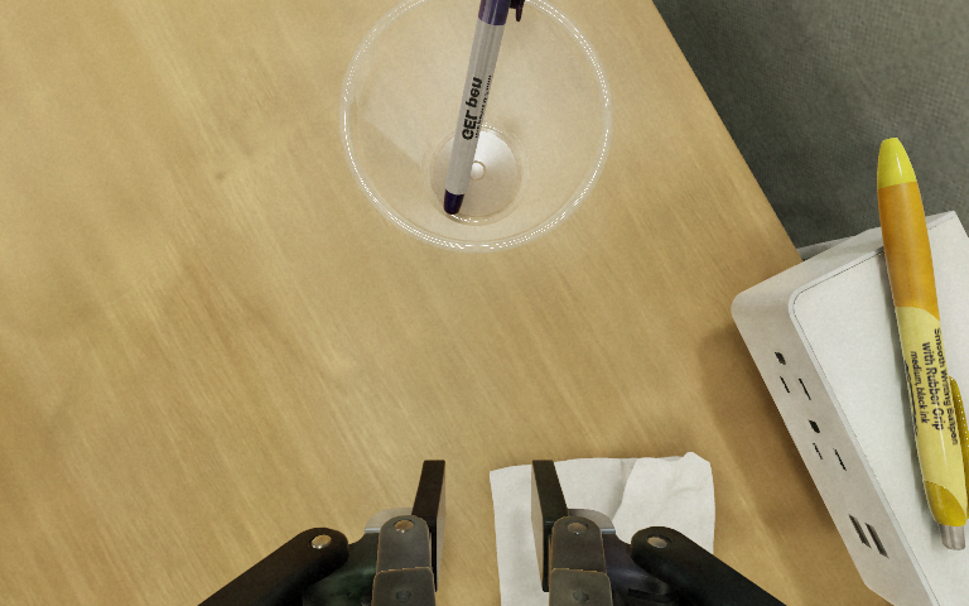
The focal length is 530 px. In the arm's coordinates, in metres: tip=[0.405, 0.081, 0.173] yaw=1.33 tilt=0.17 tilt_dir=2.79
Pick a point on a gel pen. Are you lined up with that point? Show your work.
Gel pen: pixel (496, 22)
Spot straight below the gripper: (484, 432)
Offset right in the image ≈ 0.003 m
Offset up in the image ≈ 0.162 m
Image right, in the arm's axes = (cos(yaw), sin(yaw)) = (cos(1.33), sin(1.33)) = (0.238, 0.971)
Image up, in the arm's axes = (-sin(yaw), cos(yaw)) = (-0.971, 0.238)
Move = offset right × image right + offset up × image up = 0.003 × (0.238, 0.971) + 0.162 × (-0.971, 0.238) = (-0.157, 0.041) m
New position = tip + move = (0.405, 0.081) + (-0.157, 0.041) = (0.248, 0.122) m
Length of the move = √((-0.157)² + 0.041²) = 0.162 m
Lined up (within 0.02 m)? 0.162 ≥ 0.02, so no
